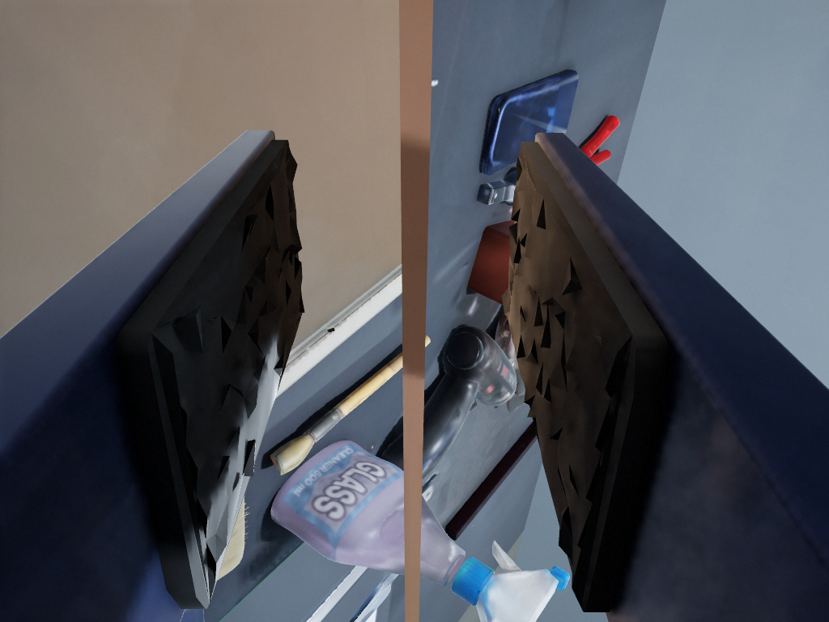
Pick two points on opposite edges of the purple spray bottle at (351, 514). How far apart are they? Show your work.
Physical size ≈ 8.7 cm
Opposite edges: (327, 558), (382, 459)
Size in pixels = √((382 − 327)² + (558 − 459)²) = 113 px
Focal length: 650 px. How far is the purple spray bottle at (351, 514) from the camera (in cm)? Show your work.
Depth = focal length × physical size ÷ size in pixels = 650 × 8.7 ÷ 113 = 50.0 cm
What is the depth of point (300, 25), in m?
0.319
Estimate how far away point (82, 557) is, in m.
0.036
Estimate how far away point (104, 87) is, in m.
0.253
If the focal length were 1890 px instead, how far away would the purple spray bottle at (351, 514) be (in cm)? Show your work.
Depth = focal length × physical size ÷ size in pixels = 1890 × 8.7 ÷ 113 = 145.5 cm
